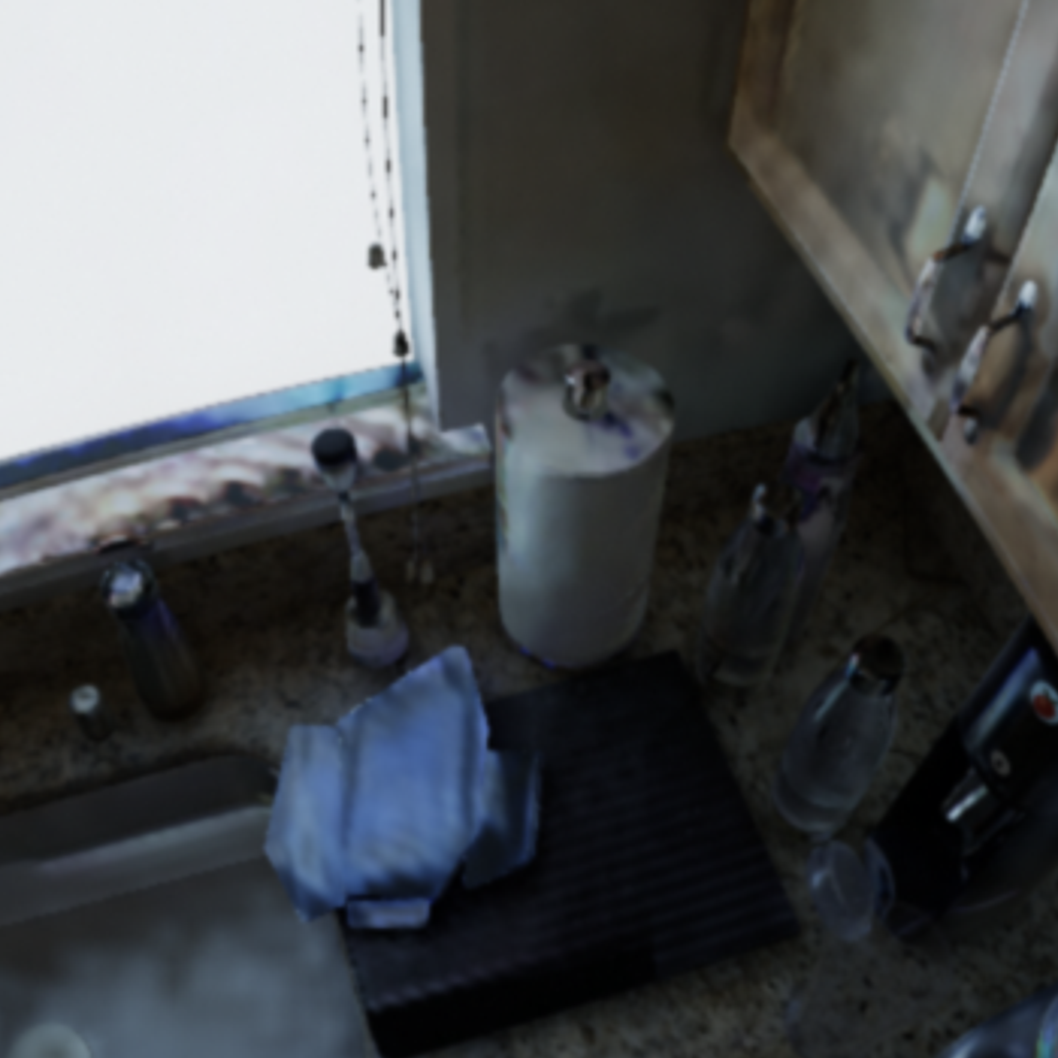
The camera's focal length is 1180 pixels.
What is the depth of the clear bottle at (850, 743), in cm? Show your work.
Physical span ~ 7.9 cm
Edges: (798, 717), (882, 760)
Apparent span = sqrt((882 - 798)**2 + (760 - 717)**2) = 94 px
Depth = focal length * physical span / apparent span = 1180 * 7.9 / 94 = 99.2 cm
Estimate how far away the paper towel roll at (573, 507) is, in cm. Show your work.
Physical span ~ 14.7 cm
Edges: (495, 507), (662, 507)
Apparent span = 662 - 495 = 167 px
Depth = focal length * physical span / apparent span = 1180 * 14.7 / 167 = 103.9 cm
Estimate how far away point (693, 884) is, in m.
1.07
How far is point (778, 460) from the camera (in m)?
1.28
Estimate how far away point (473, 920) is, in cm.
103.5
